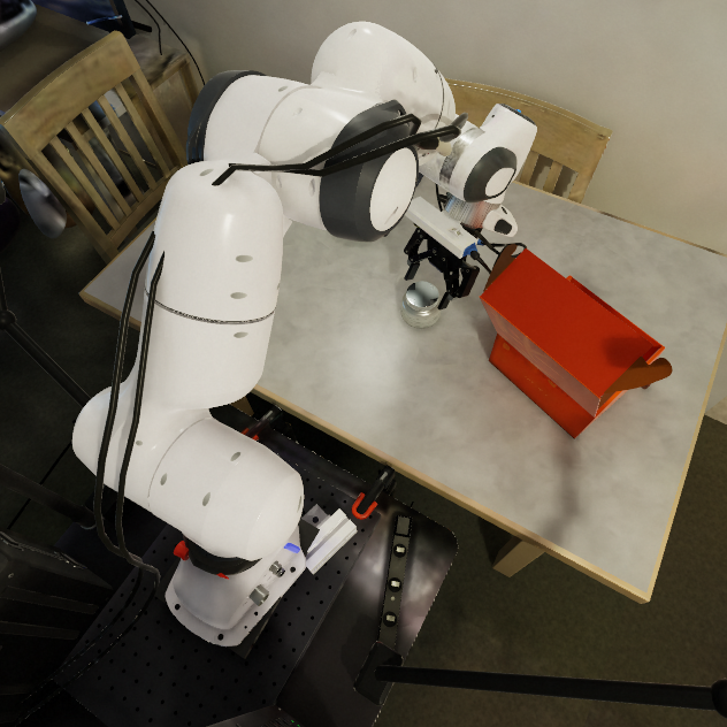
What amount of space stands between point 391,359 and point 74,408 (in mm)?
1346

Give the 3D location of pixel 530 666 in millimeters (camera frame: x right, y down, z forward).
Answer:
(446, 807, 1421)

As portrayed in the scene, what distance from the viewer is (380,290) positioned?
1115 millimetres

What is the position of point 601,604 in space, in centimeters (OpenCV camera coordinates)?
(66.3, 67.2, 148.9)

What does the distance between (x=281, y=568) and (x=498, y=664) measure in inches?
38.11

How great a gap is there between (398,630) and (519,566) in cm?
67.8

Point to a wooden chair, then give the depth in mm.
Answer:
(40, 108), 1276 mm

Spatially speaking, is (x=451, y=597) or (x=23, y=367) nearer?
(x=451, y=597)

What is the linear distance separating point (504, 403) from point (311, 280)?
1.553 feet

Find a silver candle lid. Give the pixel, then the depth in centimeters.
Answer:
(428, 296), 102.6 centimeters

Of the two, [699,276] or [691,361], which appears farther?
[699,276]

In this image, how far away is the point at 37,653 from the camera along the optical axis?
739 millimetres

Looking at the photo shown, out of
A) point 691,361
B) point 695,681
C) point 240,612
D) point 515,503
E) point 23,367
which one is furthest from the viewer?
point 23,367

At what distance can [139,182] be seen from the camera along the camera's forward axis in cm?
240.4

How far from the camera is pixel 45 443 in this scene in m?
1.787

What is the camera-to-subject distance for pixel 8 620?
65.6cm

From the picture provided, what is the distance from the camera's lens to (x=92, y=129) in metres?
1.410

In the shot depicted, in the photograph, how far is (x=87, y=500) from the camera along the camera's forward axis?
86.7 centimetres

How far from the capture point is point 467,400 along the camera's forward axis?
98.2cm
